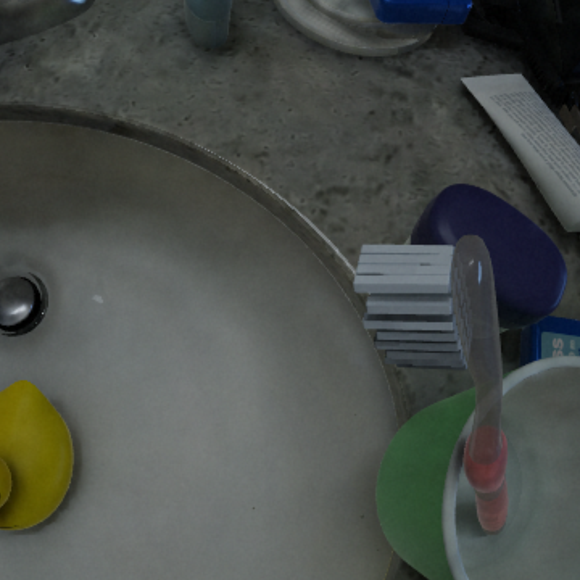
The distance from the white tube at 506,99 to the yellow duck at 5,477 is 319 millimeters.
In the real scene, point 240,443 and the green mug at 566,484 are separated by 187 millimeters, point to point.
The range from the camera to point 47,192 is 348 millimeters.
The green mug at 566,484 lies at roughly 185 millimeters from the camera.
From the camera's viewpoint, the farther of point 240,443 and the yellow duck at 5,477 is point 240,443.
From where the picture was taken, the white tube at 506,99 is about 260 millimeters away.
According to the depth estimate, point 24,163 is 322 millimeters from the camera.
